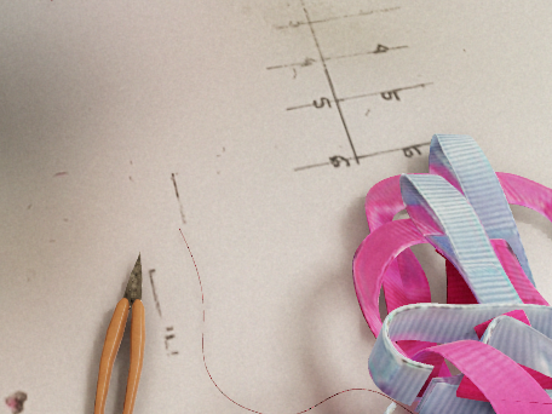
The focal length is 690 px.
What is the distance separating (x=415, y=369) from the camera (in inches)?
9.57

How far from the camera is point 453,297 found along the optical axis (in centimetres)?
33.5

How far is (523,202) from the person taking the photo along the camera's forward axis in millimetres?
367

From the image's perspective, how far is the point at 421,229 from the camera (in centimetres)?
32.0

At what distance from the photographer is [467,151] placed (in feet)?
1.18

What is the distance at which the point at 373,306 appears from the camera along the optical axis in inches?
12.10

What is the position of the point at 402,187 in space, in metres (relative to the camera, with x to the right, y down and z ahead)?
(0.061, -0.009, 0.340)

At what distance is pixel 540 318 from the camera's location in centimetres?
26.3

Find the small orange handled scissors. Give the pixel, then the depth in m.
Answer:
(138, 323), 0.322 m

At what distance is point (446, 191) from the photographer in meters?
0.33

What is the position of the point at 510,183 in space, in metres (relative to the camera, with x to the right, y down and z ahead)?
(0.121, -0.012, 0.370)
